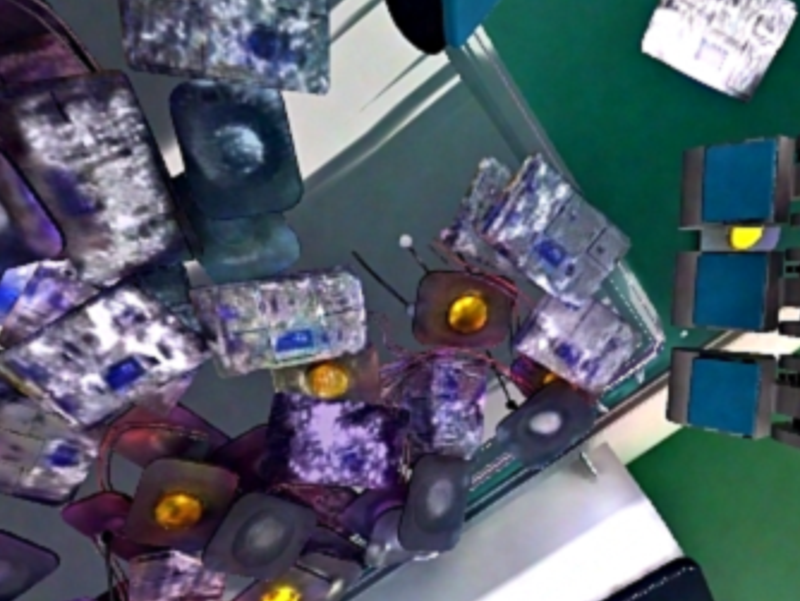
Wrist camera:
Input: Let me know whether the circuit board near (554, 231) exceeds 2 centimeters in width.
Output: yes
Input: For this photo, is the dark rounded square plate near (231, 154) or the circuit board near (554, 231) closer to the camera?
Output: the dark rounded square plate
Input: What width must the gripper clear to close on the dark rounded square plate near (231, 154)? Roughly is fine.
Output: 4 centimeters
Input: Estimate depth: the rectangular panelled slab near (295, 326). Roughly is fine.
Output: 20 centimeters
